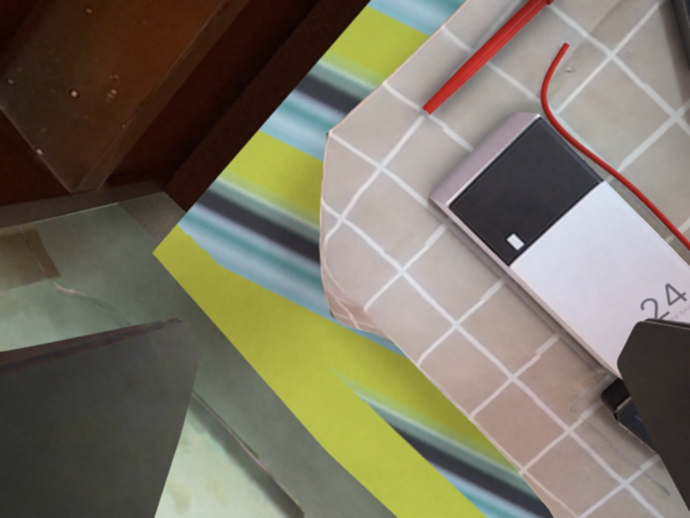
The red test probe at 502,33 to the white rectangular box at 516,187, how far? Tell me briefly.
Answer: 76 mm
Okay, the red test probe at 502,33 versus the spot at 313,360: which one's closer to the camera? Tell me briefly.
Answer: Pretty sure it's the red test probe at 502,33.
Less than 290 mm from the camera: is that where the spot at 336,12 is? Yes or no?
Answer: No.
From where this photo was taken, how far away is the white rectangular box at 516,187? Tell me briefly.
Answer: It's roughly 266 mm from the lens.
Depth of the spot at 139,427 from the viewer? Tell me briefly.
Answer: 71 mm from the camera.
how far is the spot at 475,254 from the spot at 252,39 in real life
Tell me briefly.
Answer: Roughly 422 mm in a straight line.
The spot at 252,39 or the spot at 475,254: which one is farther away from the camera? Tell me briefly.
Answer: The spot at 252,39, by depth.
